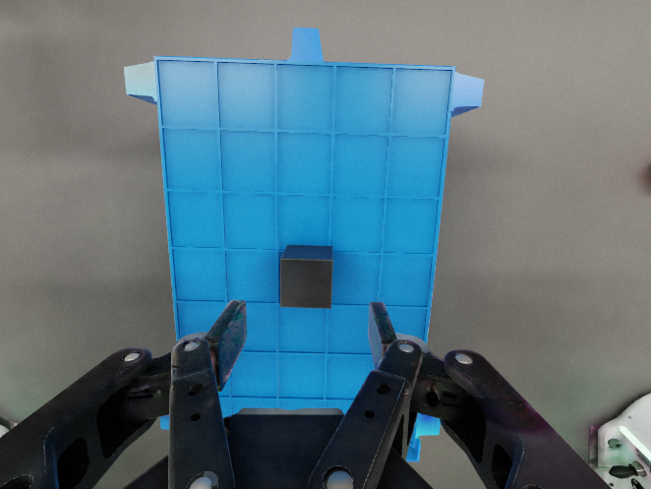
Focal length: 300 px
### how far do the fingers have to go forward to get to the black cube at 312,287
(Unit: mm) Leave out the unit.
42

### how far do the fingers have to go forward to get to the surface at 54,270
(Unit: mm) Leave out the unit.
227

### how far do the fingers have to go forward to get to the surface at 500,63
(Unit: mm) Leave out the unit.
227

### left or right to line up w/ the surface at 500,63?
right

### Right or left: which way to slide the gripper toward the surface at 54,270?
left

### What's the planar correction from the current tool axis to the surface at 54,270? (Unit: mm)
left by 350, then down by 55

